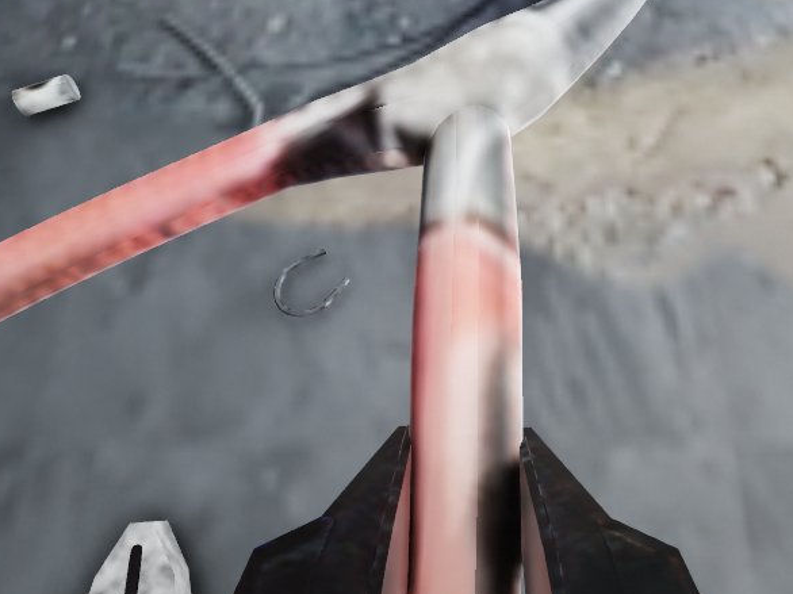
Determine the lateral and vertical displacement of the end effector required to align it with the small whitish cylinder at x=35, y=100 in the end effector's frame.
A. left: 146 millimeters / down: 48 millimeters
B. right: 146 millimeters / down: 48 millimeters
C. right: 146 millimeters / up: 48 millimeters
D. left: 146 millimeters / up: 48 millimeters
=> D.
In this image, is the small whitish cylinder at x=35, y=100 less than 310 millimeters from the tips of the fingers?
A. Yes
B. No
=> A.
